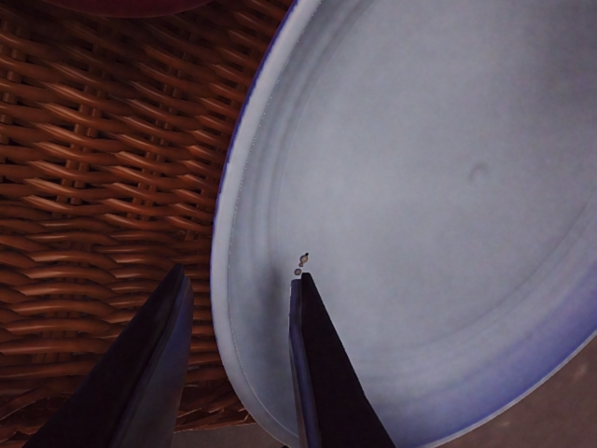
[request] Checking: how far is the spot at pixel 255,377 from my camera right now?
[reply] 13.6 cm
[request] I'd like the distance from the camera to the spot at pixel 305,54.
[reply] 11.4 cm
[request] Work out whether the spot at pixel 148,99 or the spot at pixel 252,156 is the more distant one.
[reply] The spot at pixel 148,99
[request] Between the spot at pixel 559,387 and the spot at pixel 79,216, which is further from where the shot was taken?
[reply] The spot at pixel 559,387
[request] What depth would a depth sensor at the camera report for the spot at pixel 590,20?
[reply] 15.8 cm
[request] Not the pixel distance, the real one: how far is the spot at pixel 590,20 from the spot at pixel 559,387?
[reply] 35.5 cm
